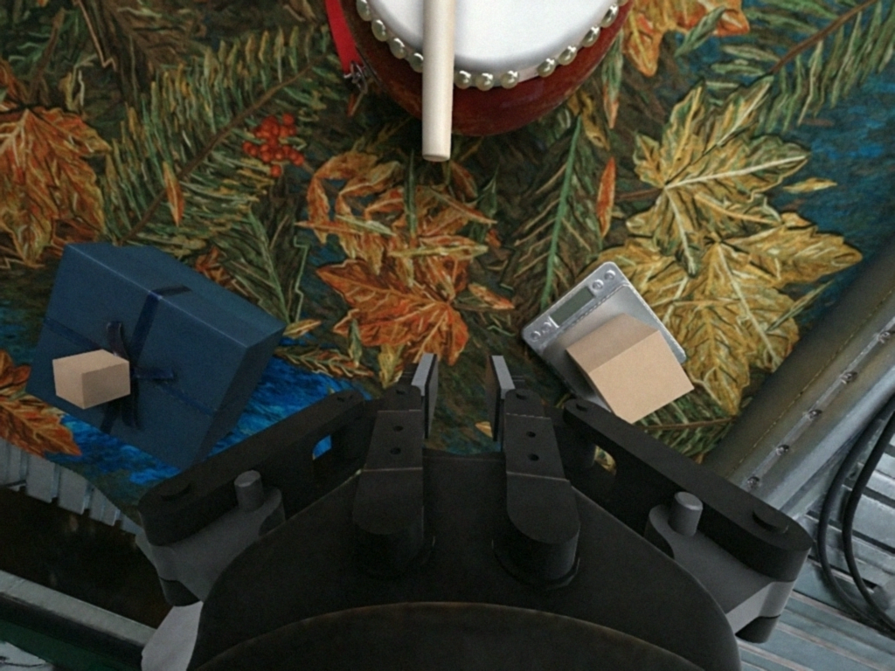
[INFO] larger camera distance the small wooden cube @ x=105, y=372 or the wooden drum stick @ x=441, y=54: small wooden cube
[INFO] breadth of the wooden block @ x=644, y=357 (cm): 6.6
